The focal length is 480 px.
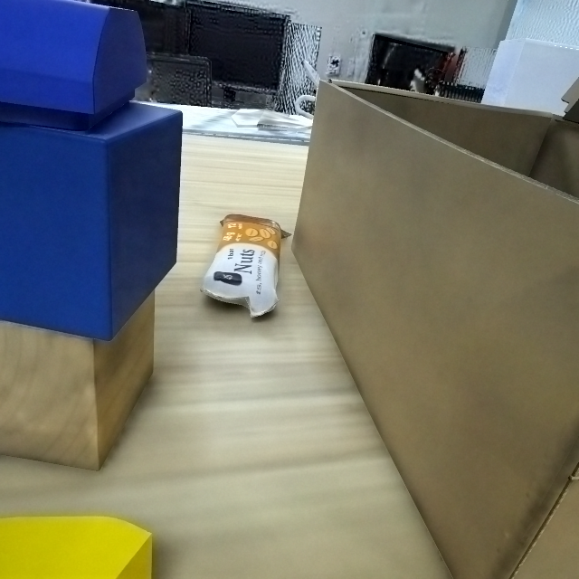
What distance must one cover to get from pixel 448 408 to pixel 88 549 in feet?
0.317

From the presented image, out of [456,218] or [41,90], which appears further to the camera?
[456,218]

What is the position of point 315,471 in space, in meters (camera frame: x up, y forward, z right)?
(-0.061, 0.162, 0.009)

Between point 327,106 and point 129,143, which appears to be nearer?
point 129,143

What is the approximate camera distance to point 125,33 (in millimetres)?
119

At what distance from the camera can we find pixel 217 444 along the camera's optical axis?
0.166 m

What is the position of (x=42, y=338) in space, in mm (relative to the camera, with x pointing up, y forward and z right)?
(-13, 127, -65)

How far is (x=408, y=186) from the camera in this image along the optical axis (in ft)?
0.542

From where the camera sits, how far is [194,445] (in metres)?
0.164

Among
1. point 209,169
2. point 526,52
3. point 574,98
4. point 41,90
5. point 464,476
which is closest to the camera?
point 41,90

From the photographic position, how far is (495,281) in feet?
0.394

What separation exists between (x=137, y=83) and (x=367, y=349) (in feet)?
0.406

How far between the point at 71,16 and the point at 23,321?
0.237 feet

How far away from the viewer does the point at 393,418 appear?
0.554 feet

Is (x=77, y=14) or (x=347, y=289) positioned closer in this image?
(x=77, y=14)

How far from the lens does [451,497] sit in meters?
0.136

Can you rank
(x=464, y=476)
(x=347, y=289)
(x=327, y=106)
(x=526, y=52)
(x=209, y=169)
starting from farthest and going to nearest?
(x=526, y=52)
(x=209, y=169)
(x=327, y=106)
(x=347, y=289)
(x=464, y=476)

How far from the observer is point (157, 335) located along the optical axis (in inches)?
8.55

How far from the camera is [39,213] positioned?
10.9 cm

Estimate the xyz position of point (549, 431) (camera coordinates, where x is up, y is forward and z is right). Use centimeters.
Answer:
(-3.0, 10.3, 5.5)

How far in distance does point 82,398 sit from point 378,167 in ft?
0.436

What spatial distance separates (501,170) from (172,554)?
0.431 ft

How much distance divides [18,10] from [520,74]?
1.987 feet
